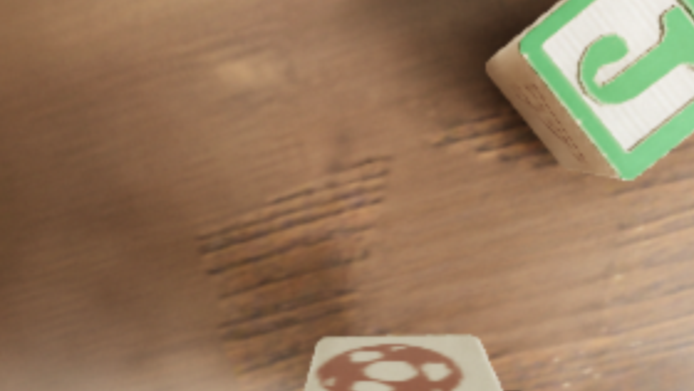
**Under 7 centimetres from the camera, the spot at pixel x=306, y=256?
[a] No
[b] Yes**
a

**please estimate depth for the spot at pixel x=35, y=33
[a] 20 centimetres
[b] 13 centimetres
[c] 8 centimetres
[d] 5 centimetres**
b

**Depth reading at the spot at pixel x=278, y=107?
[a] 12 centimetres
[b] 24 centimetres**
a

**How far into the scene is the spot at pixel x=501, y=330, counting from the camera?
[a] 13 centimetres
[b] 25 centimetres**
a

